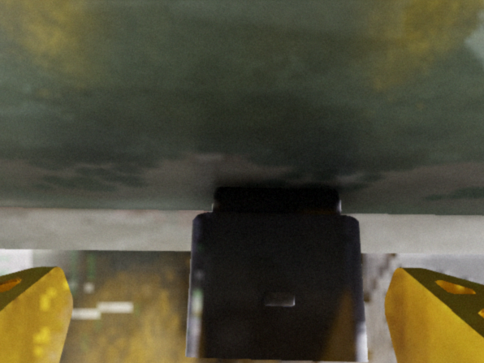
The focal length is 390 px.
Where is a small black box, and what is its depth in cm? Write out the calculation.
Pixel: (309, 267)
Edge pixels: (190, 271), (362, 276)
Span in the image = sqrt((362 - 190)^2 + (276 - 271)^2) = 172 px
Physical span: about 4.7 cm
Distance from the camera = focal length * physical span / span in the image = 390 * 4.7 / 172 = 10.7 cm
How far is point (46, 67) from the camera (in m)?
0.061
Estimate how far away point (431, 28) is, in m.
0.051
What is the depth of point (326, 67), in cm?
6.0
